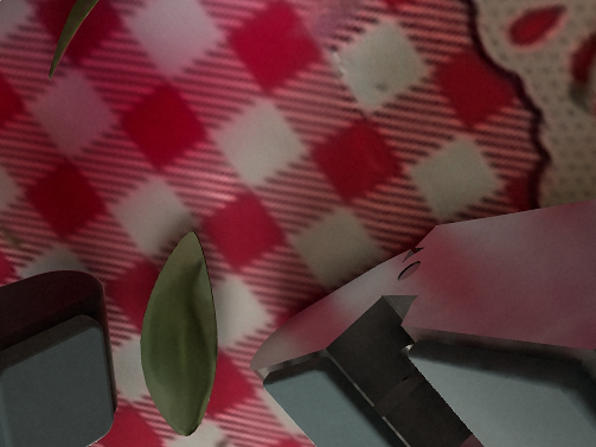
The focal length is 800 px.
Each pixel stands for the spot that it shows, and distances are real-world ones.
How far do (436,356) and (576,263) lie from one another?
0.019 metres

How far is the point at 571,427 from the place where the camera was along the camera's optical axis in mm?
72

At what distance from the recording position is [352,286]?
12.7 centimetres

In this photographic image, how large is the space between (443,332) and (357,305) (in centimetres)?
3.1

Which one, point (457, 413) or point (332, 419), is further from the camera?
point (332, 419)

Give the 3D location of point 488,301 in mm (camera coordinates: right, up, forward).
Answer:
(20, -8, 85)

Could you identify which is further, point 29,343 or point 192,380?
point 192,380

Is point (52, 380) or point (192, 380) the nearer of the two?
point (52, 380)

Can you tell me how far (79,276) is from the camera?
0.129 m

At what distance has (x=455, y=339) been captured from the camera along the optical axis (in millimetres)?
86

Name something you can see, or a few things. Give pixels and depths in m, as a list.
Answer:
- green leaf (174, 326): 0.136 m

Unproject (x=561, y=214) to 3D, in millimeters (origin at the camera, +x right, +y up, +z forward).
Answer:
(30, 1, 91)

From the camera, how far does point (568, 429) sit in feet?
0.241

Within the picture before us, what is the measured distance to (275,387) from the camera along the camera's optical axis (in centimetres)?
12.1

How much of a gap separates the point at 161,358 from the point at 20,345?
0.100 feet

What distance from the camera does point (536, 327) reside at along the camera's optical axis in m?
0.074

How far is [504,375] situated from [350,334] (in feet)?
0.126

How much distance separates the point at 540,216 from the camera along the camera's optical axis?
0.094 meters
